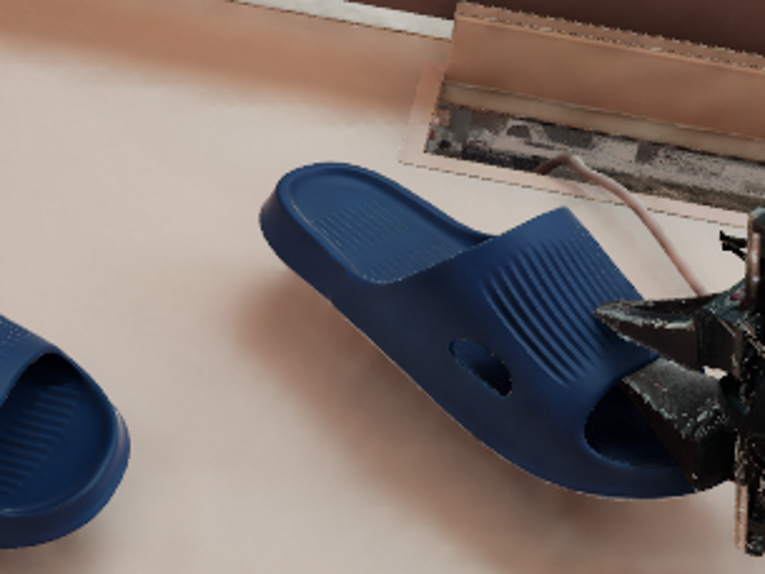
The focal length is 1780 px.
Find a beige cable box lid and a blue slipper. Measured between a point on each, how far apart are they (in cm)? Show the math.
Beige cable box lid: pixel (633, 71), depth ≈ 115.2 cm
Blue slipper: pixel (457, 332), depth ≈ 83.4 cm
Difference in the image plane ≈ 19.3 cm
Depth difference = 115.2 − 83.4 = 31.8 cm
Distance = √(difference in the image plane² + depth difference²) = √(19.3² + 31.8²) = 37.2 cm
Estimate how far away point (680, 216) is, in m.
1.075
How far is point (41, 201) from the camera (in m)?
1.025
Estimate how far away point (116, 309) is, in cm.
95.3
